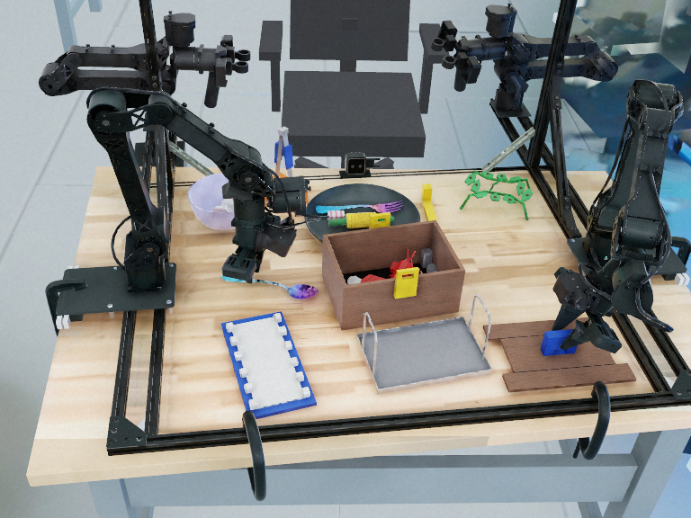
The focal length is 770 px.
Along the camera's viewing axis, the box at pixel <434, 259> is 155 cm out.
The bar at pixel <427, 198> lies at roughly 175 cm from the camera.
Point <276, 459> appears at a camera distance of 122 cm.
